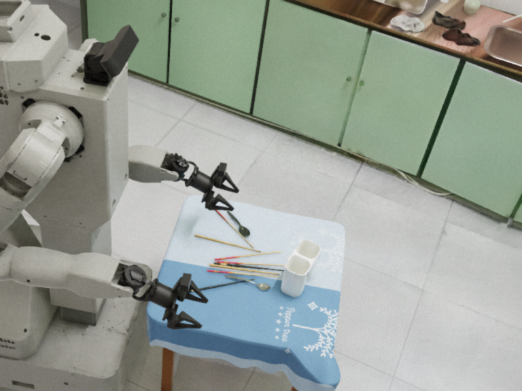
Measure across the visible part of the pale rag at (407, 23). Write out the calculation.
Physical size: about 15.6 cm
Edges: (390, 20), (425, 27)
Size in the image = sqrt((425 - 390)^2 + (27 - 20)^2) = 36 px
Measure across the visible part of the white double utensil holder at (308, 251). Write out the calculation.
Physical size: about 18.7 cm
Edges: (286, 293), (312, 242)
Size in the image = sqrt((312 - 286)^2 + (293 - 242)^2) = 57 px
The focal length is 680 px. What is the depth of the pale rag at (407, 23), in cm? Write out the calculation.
Distance from the camera = focal length * physical size / size in the image = 680 * 15.6 / 36 = 294.7 cm
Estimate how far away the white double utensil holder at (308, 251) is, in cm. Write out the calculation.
Distance from the camera = focal length * physical size / size in the image = 680 * 18.7 / 57 = 223.1 cm
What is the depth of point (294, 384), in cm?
212.1
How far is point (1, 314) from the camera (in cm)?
214.0
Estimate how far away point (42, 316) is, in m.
2.211
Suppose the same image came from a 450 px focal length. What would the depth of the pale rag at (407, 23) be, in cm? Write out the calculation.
Distance from the camera = focal length * physical size / size in the image = 450 * 15.6 / 36 = 195.0 cm
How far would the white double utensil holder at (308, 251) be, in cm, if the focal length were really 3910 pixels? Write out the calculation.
Distance from the camera = focal length * physical size / size in the image = 3910 * 18.7 / 57 = 1282.8 cm
